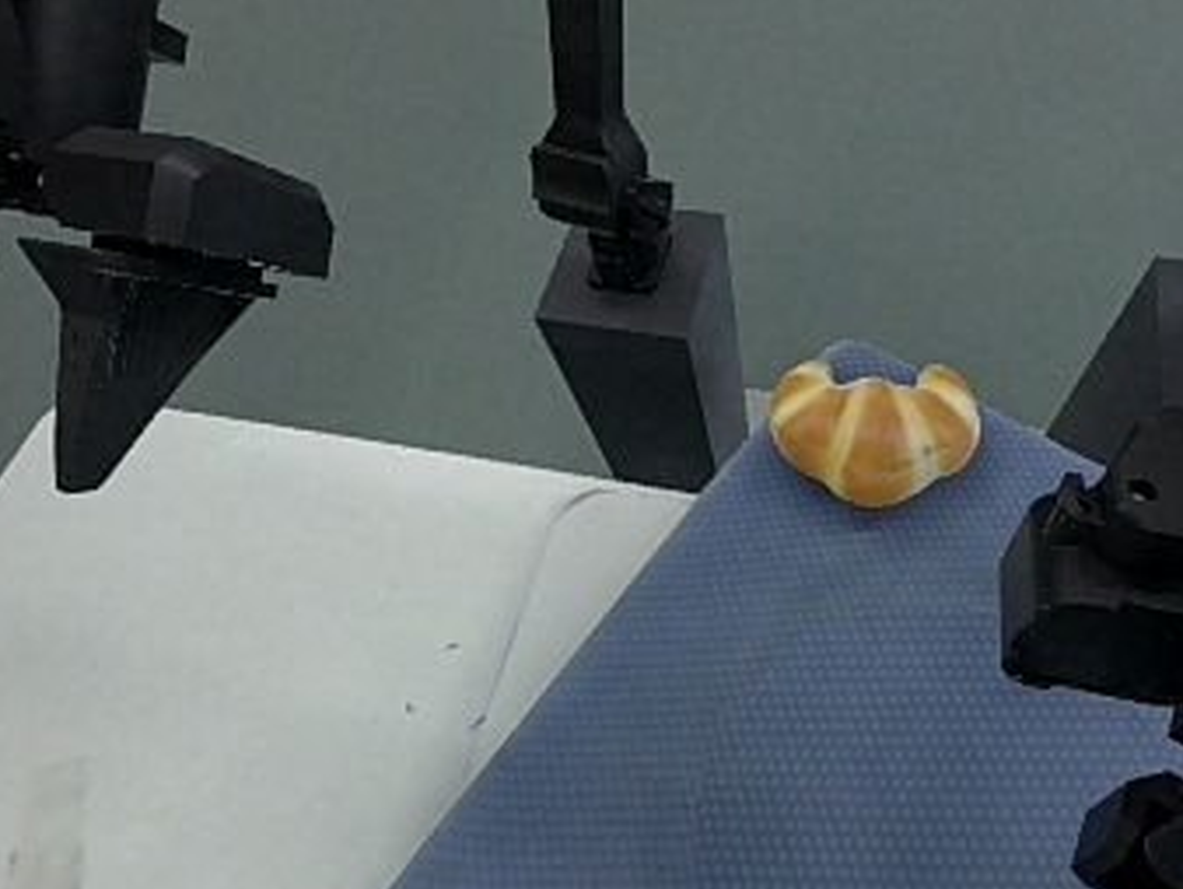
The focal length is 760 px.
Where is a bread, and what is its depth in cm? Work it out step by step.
Pixel: (922, 442)
Edges: (774, 431), (976, 437)
Size in pixels = √((976 - 774)² + (437 - 431)²) = 202 px
Real size ≈ 9.4 cm
Distance = focal length × real size / size in pixels = 760 × 9.4 / 202 = 35.4 cm
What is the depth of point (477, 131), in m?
1.851
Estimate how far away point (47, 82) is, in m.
0.212
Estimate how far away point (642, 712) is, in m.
0.338
